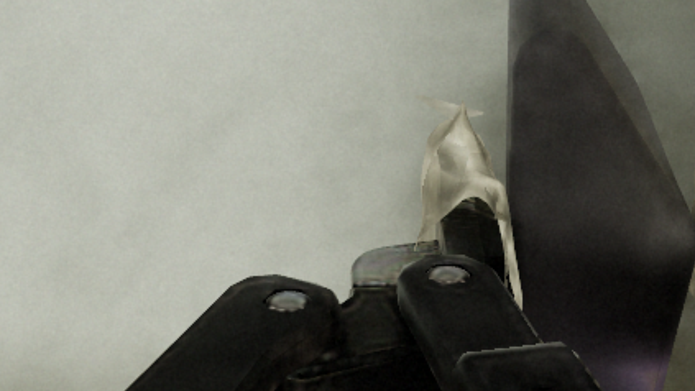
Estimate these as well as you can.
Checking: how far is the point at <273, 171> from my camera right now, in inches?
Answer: 11 inches
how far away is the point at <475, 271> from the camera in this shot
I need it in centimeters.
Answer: 12 centimeters
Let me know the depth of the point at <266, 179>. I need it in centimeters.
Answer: 29 centimeters
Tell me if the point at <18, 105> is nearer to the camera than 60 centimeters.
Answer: Yes
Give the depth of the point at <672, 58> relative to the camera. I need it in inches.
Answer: 11 inches
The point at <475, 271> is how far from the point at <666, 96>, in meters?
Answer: 0.17 meters
